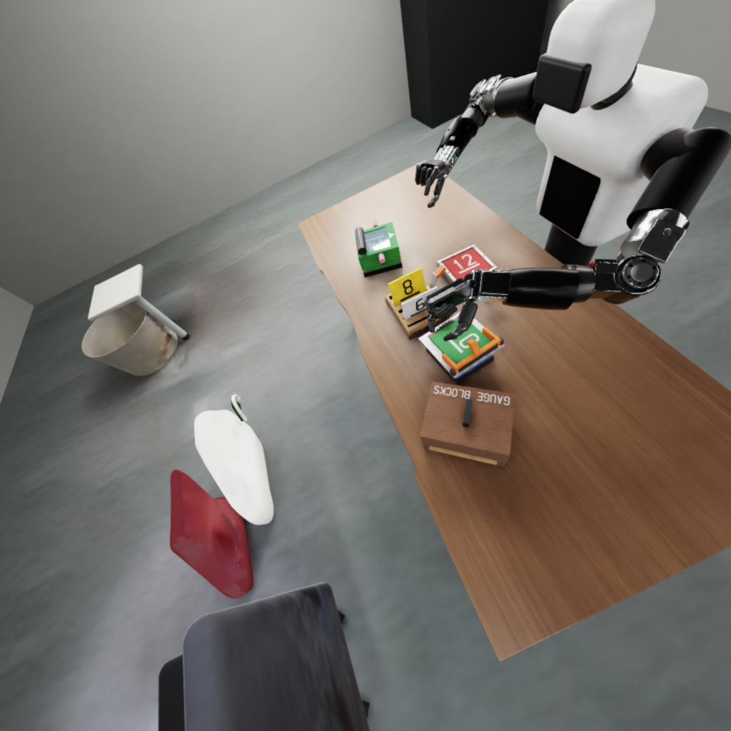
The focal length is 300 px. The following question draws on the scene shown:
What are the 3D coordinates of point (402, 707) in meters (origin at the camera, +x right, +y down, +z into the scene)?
(0.130, 1.209, 1.068)

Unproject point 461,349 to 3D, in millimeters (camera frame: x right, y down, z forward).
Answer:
(248, -41, 778)

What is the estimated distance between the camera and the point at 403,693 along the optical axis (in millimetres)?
1084

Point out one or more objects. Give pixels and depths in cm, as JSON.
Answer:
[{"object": "brown wooden box", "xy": [457, 425], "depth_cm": 66.7}]

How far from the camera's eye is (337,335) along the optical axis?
200.2 centimetres

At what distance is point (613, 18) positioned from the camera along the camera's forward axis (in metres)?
0.506

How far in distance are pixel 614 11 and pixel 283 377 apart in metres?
1.842

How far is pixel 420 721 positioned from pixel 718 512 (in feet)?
3.813

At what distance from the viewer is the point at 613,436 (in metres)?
0.673

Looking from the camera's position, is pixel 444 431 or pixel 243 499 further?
pixel 243 499

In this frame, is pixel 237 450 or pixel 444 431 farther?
pixel 237 450

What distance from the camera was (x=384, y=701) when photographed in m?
1.086

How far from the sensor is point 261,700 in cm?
52.9

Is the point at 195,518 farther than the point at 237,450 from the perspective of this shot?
No

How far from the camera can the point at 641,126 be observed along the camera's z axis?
0.614 m

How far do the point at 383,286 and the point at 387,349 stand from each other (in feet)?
0.890

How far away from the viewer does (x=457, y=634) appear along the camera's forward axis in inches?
44.35

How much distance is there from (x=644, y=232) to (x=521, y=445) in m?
0.484
